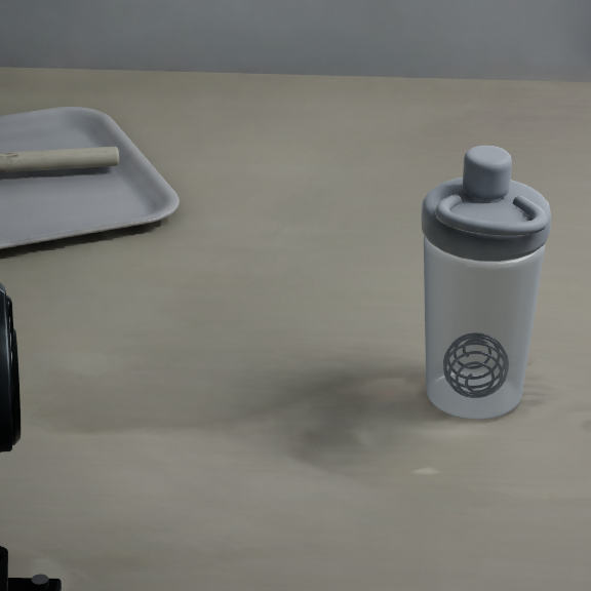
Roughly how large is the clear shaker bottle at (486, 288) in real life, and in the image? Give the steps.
Real size ~ 16.4 cm
Endpoints: (486, 145), (486, 418)
Size in the image = 418 - 145 = 273 px
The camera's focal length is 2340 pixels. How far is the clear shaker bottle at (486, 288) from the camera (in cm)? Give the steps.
Depth = focal length * real size / size in the image = 2340 * 16.4 / 273 = 140.6 cm
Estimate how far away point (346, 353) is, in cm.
146.4
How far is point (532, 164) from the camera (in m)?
1.714
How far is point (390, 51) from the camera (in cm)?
183.5
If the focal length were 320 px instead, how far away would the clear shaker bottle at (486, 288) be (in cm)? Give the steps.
Depth = focal length * real size / size in the image = 320 * 16.4 / 273 = 19.2 cm
